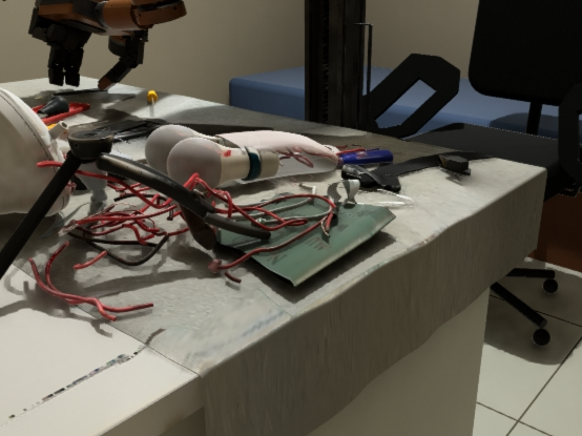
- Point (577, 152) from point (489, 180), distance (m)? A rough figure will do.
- About 1.01 meters.
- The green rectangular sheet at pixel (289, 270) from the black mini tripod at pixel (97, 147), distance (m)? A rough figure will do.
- About 0.18 meters.
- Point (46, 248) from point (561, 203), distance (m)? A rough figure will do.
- About 1.98 meters.
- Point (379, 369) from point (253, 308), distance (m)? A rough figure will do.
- About 0.17 meters.
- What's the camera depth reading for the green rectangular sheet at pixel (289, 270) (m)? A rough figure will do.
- Close to 0.49 meters.
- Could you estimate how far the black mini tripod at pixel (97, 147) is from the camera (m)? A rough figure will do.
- Maybe 0.51 meters.
